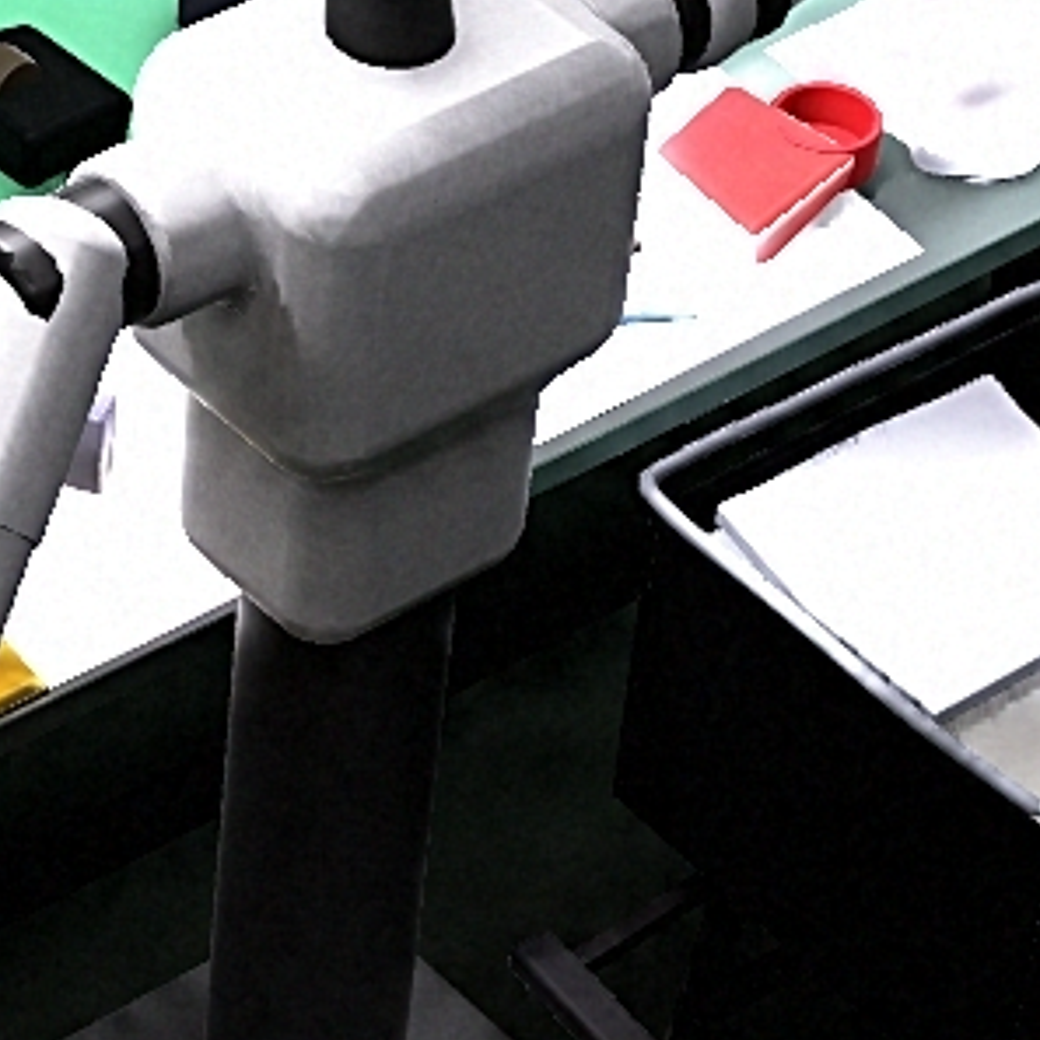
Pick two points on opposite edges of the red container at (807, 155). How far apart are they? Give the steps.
True size ≈ 11.1 cm
Edge pixels: (711, 101), (814, 216)
Size in the image = √((814 - 711)² + (216 - 101)²) = 154 px
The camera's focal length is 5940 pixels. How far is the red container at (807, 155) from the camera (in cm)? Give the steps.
Distance = focal length · true size / size in the image = 5940 · 11.1 / 154 = 428.1 cm
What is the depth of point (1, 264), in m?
3.172
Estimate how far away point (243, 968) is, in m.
3.700
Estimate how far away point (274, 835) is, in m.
3.613
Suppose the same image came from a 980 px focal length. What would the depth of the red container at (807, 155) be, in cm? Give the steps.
Distance = focal length · true size / size in the image = 980 · 11.1 / 154 = 70.6 cm
